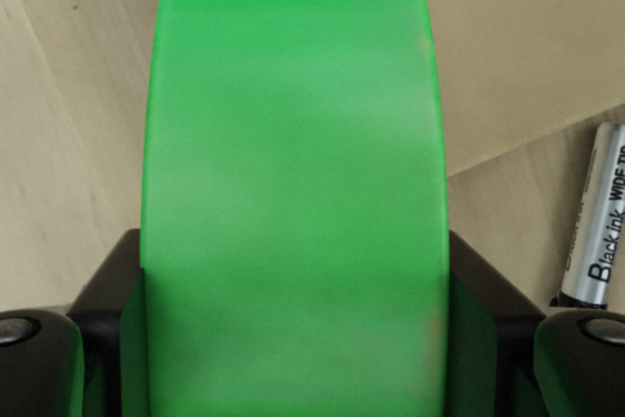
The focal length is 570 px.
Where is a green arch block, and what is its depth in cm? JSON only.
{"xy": [238, 128], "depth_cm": 7.7}
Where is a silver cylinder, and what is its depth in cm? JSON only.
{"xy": [587, 257], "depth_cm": 28.6}
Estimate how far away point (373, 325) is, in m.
0.074
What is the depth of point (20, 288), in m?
0.309
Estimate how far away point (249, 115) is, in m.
0.077
